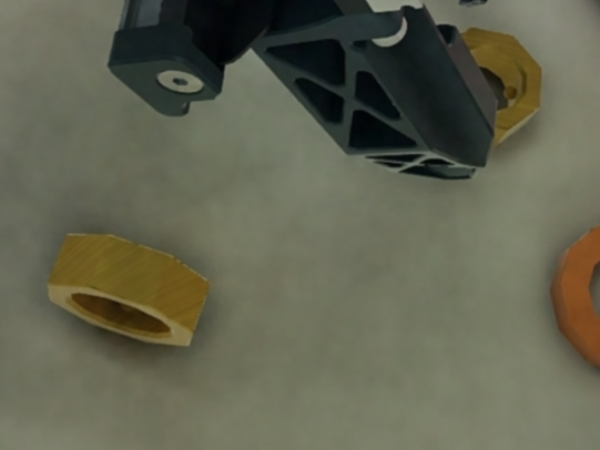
depth at the surface at [552, 102]: 24 centimeters
straight-line distance the small nut located at [505, 65] to the big nut located at [99, 280]: 10 centimeters
the small nut located at [505, 65] depth from viewpoint: 23 centimeters
